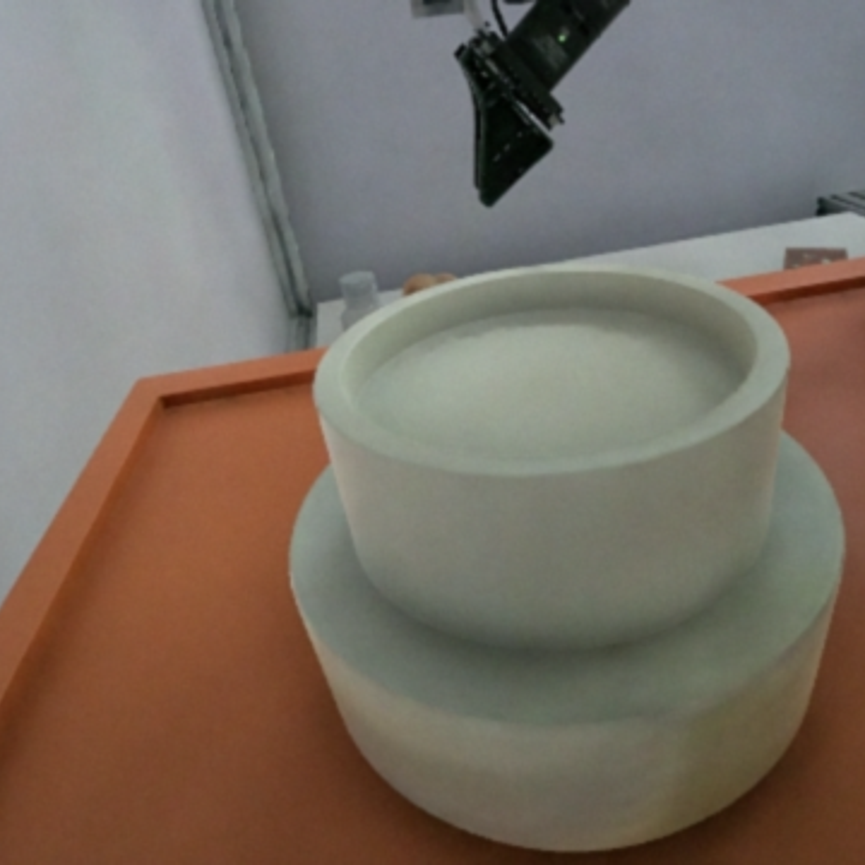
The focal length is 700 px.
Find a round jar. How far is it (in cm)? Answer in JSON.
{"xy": [609, 491], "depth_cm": 5.1}
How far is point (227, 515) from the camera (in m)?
0.123
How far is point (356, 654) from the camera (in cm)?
6.2
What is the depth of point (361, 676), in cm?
6.1
